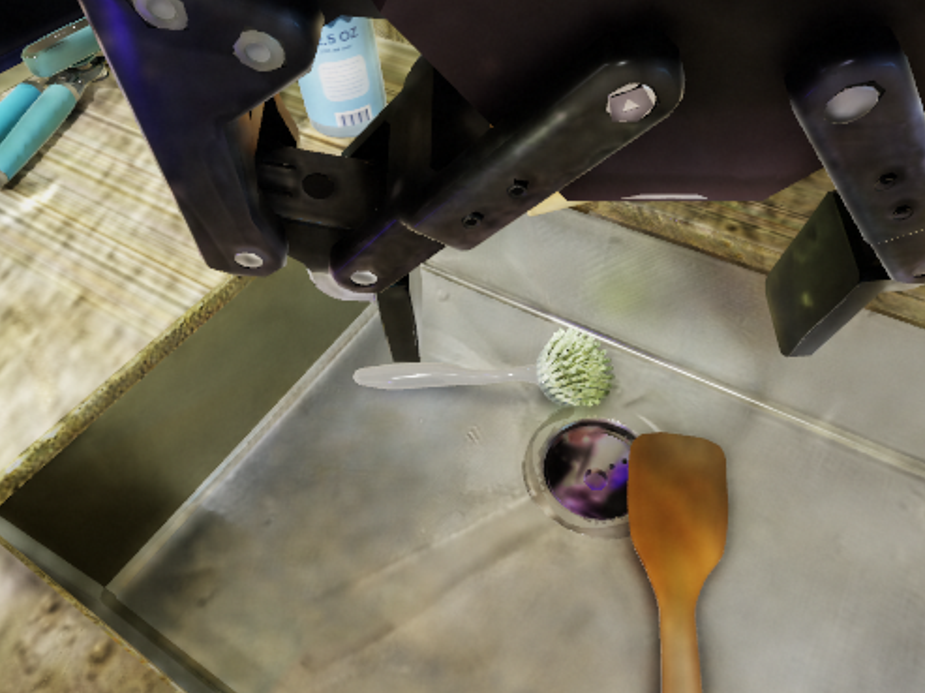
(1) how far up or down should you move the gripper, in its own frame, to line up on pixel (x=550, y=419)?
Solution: The up/down move of the end effector in its own frame that lines it up with pixel (x=550, y=419) is 108 mm up.
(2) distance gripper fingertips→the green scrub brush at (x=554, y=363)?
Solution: 373 mm, roughly.
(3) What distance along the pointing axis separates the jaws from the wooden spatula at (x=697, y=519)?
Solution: 332 mm from the fingertips.
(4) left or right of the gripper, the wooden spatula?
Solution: That's right.
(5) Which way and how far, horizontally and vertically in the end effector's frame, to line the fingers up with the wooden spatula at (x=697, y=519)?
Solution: You'd move 135 mm to the right and 19 mm up.
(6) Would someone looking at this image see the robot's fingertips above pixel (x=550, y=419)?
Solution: Yes.
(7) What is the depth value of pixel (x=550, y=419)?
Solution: I'd say 555 mm.
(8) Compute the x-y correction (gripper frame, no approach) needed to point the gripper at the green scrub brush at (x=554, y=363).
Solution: The alignment correction needed for the green scrub brush at (x=554, y=363) in the tool frame is 38 mm to the right and 146 mm up.
